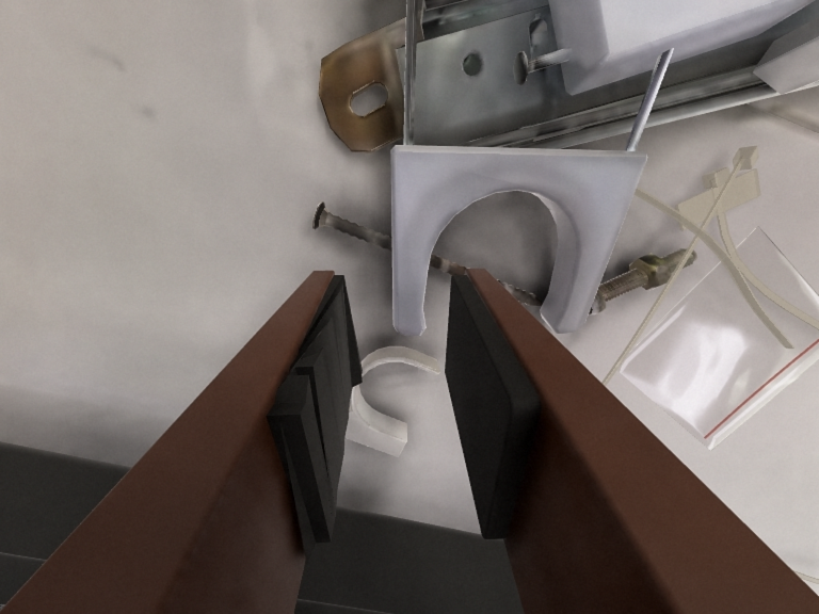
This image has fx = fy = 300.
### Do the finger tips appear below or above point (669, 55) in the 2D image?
Below

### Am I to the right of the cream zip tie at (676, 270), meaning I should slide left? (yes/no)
No

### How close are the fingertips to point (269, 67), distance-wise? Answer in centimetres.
7.9 cm

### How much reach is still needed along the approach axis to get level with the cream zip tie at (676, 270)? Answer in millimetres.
21 mm

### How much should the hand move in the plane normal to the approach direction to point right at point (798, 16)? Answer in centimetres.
9.2 cm to the right, 6.2 cm up

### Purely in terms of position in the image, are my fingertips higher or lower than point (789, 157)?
Lower

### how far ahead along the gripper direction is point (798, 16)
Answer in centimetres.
3.1 cm

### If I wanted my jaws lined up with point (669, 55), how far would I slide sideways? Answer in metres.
0.054 m to the right

